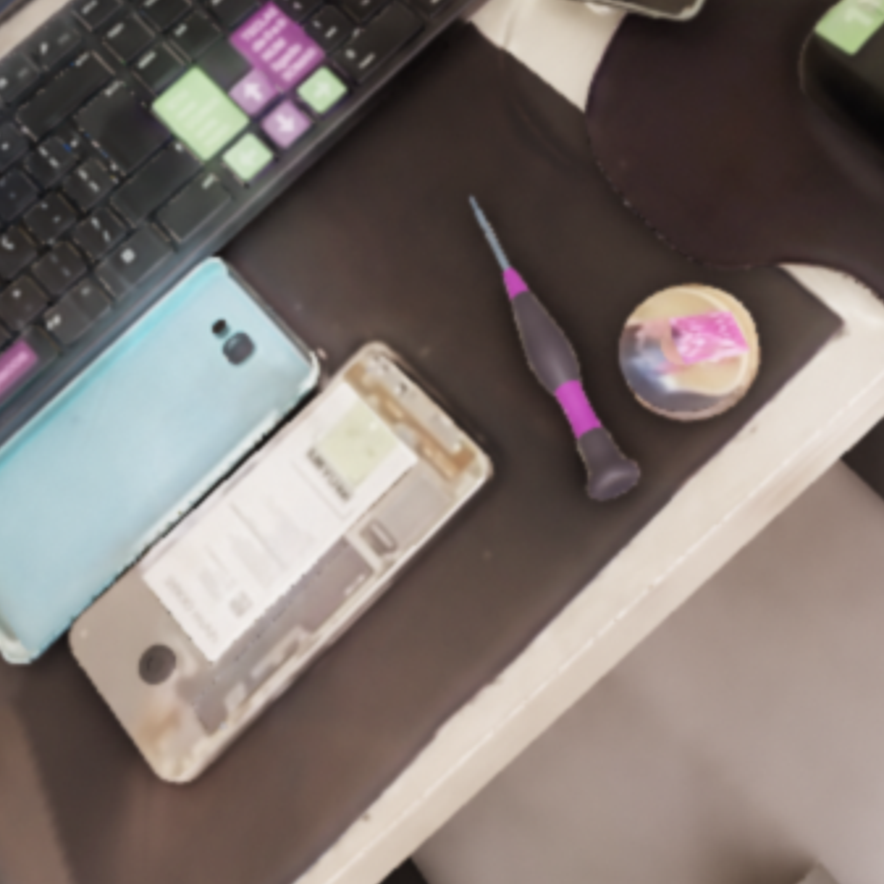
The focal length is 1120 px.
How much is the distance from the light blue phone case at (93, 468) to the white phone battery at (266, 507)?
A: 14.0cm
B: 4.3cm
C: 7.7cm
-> C
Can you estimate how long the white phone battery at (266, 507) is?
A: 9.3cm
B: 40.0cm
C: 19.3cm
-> A
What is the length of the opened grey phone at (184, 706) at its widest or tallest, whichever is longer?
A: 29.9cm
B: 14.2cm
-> B
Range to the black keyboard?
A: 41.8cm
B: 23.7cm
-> A
